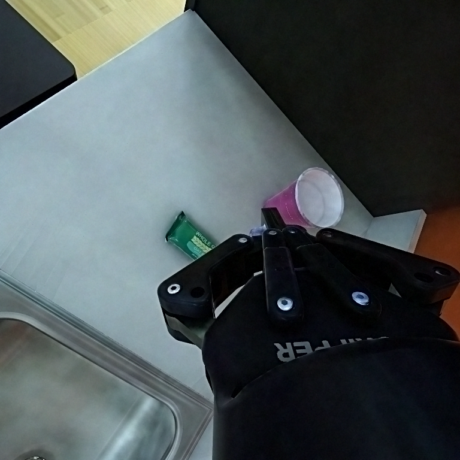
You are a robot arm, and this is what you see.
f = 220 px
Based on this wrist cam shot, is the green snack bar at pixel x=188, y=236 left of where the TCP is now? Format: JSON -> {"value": true}
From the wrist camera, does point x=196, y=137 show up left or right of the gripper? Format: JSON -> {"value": "left"}
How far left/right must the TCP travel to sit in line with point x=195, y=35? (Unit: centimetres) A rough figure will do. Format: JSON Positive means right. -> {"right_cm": -9}
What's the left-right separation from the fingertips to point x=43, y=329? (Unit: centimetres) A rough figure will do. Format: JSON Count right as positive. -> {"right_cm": -26}
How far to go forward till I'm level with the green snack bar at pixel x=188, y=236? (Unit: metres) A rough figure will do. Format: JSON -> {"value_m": 0.13}
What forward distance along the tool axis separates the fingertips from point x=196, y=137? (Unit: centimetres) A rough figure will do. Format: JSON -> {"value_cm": 26}
